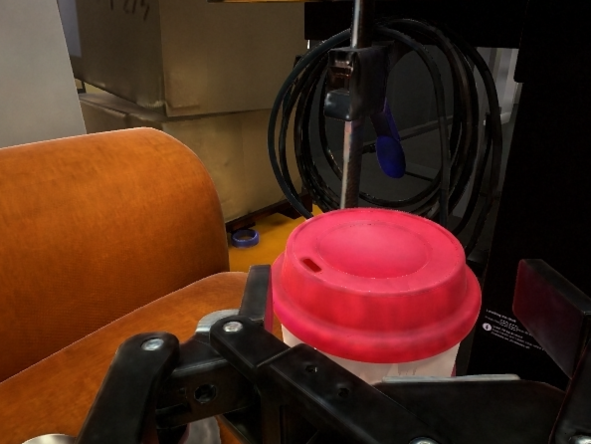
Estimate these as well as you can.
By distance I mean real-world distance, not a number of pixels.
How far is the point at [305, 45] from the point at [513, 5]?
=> 1.07 m
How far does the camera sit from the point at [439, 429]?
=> 0.08 m
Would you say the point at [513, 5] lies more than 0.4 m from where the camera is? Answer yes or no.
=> no
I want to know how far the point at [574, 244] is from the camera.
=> 0.33 m
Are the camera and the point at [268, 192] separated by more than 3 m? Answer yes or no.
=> no
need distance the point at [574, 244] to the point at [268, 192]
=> 1.25 m
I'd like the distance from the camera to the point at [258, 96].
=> 1.25 m
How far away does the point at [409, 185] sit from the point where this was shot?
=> 1.94 m
